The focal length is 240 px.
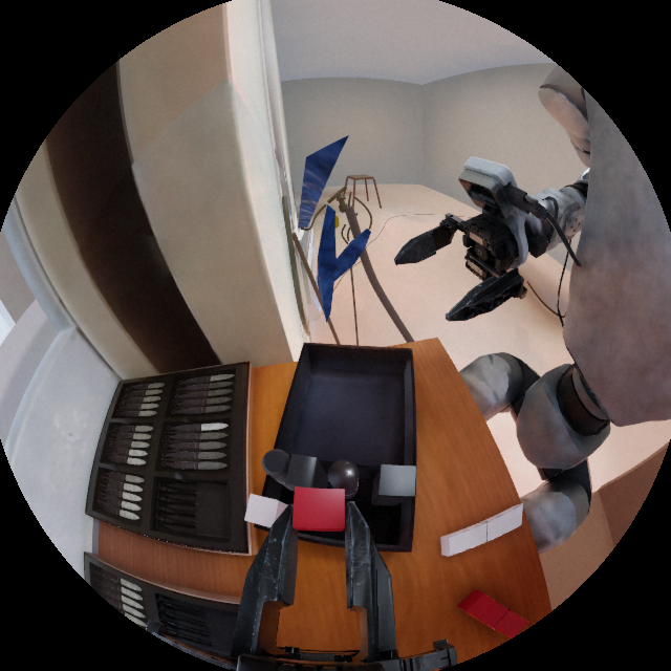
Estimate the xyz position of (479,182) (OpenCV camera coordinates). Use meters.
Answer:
(0.112, -0.119, 0.138)

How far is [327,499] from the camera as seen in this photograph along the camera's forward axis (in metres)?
0.087

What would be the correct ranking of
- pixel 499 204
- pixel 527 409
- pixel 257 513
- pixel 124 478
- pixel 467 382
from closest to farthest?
pixel 257 513 < pixel 499 204 < pixel 124 478 < pixel 527 409 < pixel 467 382

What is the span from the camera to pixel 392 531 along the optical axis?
159 mm

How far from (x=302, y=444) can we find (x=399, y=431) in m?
0.101

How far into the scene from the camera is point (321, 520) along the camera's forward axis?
80 millimetres

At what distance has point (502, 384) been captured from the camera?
283 mm

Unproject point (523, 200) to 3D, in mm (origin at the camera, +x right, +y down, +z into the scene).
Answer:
(139, -99, 120)

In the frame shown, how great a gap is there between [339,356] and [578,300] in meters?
0.266

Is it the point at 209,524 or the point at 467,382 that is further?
the point at 467,382

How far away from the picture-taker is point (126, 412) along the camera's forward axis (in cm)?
23.7

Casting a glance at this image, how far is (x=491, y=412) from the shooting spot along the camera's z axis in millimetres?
295

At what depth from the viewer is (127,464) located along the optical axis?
0.618 ft

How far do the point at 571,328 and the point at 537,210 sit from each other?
0.131 metres

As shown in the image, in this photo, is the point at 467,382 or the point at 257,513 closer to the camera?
the point at 257,513

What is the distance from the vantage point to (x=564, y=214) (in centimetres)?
15.6

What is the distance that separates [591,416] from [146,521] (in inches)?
18.94
